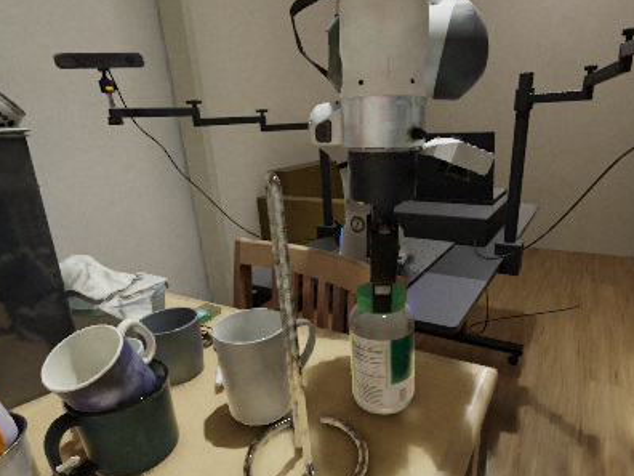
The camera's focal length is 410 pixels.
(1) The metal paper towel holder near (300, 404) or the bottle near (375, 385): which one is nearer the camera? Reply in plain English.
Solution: Going with the metal paper towel holder.
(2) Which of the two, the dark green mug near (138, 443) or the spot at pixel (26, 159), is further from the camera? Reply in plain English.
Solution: The spot at pixel (26, 159), by depth.
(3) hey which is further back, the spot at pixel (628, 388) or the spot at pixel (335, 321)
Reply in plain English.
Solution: Farther: the spot at pixel (628, 388)
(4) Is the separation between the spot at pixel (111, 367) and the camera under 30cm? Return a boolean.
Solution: False
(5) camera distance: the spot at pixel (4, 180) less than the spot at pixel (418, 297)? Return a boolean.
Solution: True
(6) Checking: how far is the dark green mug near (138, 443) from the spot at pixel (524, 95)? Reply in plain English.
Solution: Around 106.9cm, point to point.
